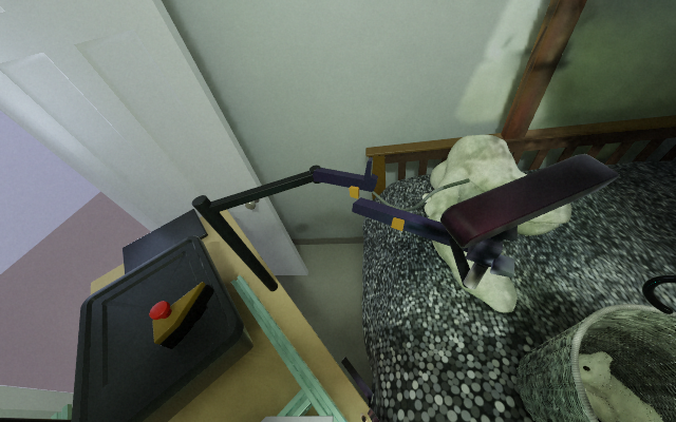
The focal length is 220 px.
**In the actual world, pixel 301,165 is how far from the black hanger near 651,300? Use cm.**
127.2 cm.

**In the actual world, pixel 453,190 is how far from pixel 544,283? Use cm.**
39.5 cm.

**In the actual world, pixel 109,327 is how far from pixel 354,116? Use cm.**
114.1 cm.

**In the actual world, pixel 510,82 is how far from pixel 326,189? Use cm.**
101.9 cm.

**what is distance of pixel 326,189 to the camera
Use cm.**
145.0 cm.

**Camera-wise, pixel 510,82 or the black hanger near 651,300, which is closer?**
The black hanger near 651,300.

